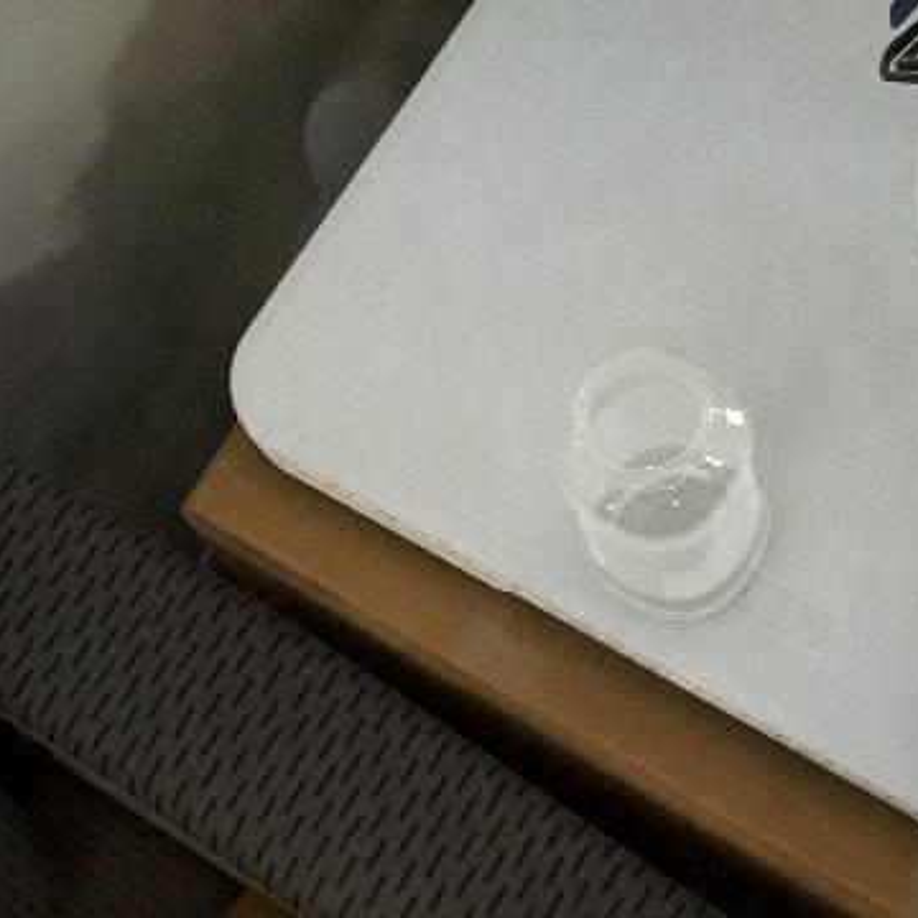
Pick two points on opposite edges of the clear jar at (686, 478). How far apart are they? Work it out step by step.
True size ~ 8.1 cm
Edges: (571, 504), (750, 464)
Apparent size = sqrt((750 - 571)**2 + (504 - 464)**2) = 183 px
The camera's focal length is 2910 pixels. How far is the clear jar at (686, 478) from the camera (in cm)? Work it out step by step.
Depth = focal length * true size / apparent size = 2910 * 8.1 / 183 = 128.8 cm
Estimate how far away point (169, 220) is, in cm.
180.0
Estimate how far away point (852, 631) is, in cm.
138.2
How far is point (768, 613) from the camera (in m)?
1.390
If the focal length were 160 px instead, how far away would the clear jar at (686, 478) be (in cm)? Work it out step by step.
Depth = focal length * true size / apparent size = 160 * 8.1 / 183 = 7.1 cm
